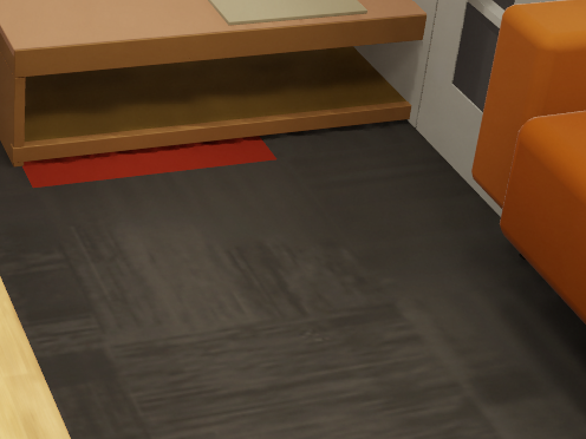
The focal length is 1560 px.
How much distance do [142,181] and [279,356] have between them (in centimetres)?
69.1

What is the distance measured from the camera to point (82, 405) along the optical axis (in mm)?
2813

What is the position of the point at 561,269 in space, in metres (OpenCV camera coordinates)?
(0.498, 0.094, 2.932)

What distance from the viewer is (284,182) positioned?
357.2cm

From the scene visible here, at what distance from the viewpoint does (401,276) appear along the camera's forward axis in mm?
3291

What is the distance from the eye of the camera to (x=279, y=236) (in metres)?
3.373

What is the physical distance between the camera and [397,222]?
3.476 metres

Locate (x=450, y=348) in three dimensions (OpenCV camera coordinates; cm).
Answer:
(31.0, 25.5, 309.1)

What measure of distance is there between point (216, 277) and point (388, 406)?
0.503 meters

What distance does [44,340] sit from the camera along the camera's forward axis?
9.728 feet

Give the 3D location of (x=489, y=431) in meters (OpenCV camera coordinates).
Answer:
(0.361, 0.390, 2.885)

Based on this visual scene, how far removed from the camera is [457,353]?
3081mm

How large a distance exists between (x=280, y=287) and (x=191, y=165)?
0.509m

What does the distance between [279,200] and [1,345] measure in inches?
70.96

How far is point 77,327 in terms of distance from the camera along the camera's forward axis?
9.883 feet

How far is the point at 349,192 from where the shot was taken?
3.562 metres

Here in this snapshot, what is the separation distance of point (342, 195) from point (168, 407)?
88.6 cm

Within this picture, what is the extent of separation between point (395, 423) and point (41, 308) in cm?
73.4
